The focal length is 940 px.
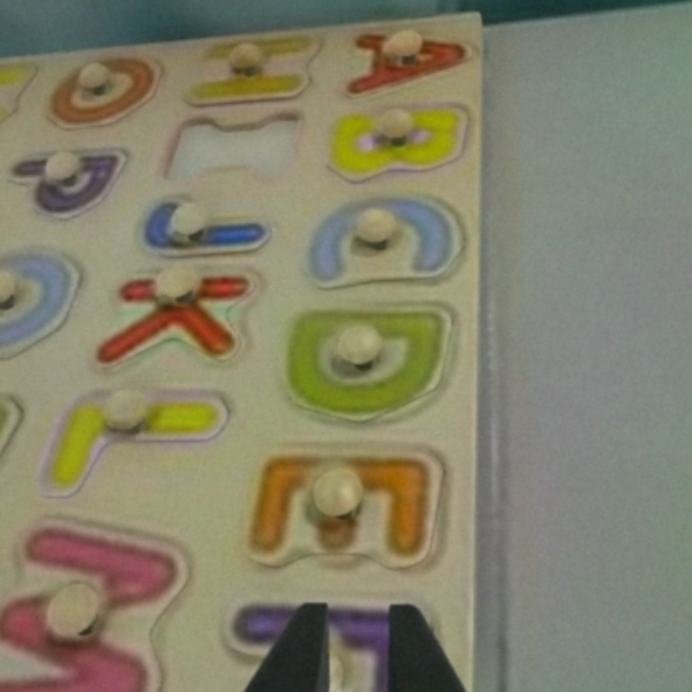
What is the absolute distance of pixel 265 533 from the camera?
0.666 ft

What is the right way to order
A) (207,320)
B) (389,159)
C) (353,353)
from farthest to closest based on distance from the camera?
(389,159)
(207,320)
(353,353)

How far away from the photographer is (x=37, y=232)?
0.286 meters

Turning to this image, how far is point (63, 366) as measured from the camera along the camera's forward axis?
249 millimetres

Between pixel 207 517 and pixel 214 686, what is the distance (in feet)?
0.122

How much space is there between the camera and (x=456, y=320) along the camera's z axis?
0.229 m

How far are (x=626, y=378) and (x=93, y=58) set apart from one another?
233 millimetres

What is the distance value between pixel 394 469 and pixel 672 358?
7.0 cm

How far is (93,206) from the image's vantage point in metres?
0.288

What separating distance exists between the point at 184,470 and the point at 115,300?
0.206 feet

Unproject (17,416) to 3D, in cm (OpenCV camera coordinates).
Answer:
(-8.2, 1.7, 24.0)

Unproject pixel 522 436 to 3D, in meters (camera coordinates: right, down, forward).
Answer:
(0.040, 0.020, 0.213)

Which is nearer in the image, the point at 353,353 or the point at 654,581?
the point at 654,581

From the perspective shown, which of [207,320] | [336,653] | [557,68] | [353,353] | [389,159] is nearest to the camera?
[336,653]

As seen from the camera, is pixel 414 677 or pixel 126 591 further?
pixel 126 591

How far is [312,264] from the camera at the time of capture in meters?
0.251

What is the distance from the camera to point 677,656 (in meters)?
0.176

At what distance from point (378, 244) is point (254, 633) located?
10.5 cm

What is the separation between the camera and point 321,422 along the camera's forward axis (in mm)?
219

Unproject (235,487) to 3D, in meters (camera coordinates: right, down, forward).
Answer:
(-0.025, 0.031, 0.213)

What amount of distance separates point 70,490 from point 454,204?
122mm

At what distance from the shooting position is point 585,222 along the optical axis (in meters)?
0.249
